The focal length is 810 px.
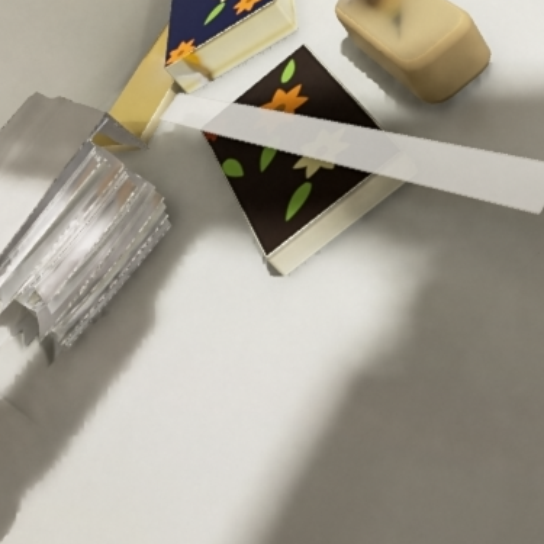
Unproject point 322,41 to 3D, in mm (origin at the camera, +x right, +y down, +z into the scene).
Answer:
(35, -158, 538)

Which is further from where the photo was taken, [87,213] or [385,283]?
[87,213]

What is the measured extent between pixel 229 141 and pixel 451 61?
0.493 ft

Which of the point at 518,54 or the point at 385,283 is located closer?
the point at 385,283

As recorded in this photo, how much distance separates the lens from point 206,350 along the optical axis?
43.5cm

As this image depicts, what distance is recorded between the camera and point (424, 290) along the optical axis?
0.372m

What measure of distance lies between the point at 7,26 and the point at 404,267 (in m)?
0.414

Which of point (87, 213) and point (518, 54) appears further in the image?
point (87, 213)

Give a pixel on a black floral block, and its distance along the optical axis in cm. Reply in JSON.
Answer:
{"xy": [282, 198], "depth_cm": 43.8}

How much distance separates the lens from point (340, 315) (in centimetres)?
39.3

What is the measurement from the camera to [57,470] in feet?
1.479

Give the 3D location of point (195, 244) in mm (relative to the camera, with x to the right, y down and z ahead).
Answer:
(-47, -18, 493)

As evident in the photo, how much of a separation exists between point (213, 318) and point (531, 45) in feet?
0.734

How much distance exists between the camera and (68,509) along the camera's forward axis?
42.8 centimetres

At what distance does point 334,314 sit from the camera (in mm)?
396

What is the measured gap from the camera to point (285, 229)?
42.2 centimetres

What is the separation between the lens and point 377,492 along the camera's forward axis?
0.331 metres

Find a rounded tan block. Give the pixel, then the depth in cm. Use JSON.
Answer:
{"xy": [411, 35], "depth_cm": 42.3}

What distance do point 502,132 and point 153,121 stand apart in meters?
0.290
